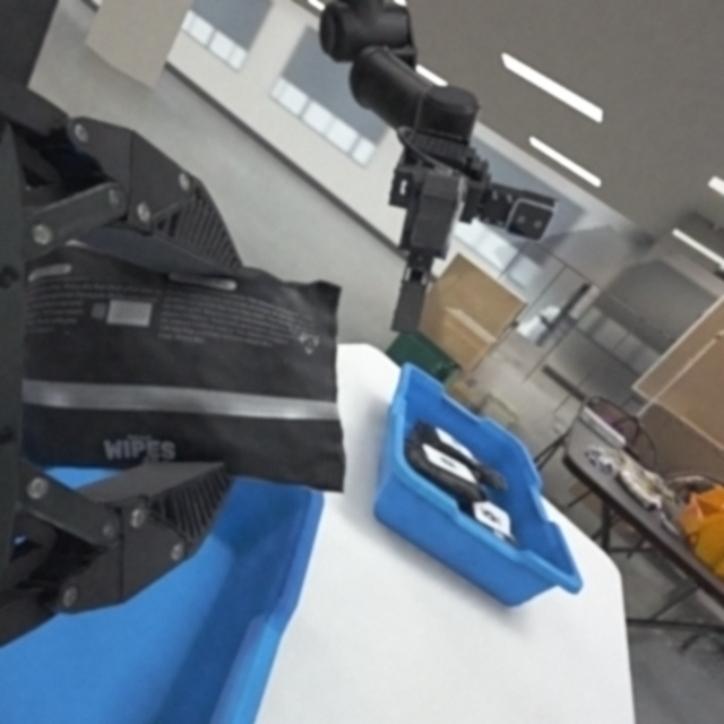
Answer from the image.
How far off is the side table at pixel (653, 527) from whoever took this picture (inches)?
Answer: 47.2 inches
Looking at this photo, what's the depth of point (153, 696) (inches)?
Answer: 10.0 inches
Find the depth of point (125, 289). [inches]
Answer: 6.7 inches
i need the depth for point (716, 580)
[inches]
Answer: 45.9 inches
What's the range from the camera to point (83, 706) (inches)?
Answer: 9.2 inches
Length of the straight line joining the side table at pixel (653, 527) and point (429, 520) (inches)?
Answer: 39.5 inches
